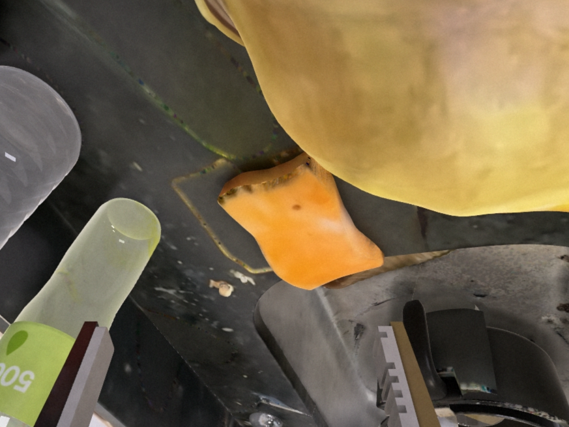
Between the black container near (482, 380) and the surface at (367, 261), the one that comes first in depth is the surface at (367, 261).
Measured from the camera, the surface at (388, 277) is 0.587 meters away.
Going straight from the surface at (452, 135) to the black container near (482, 380) covers 0.454 meters.
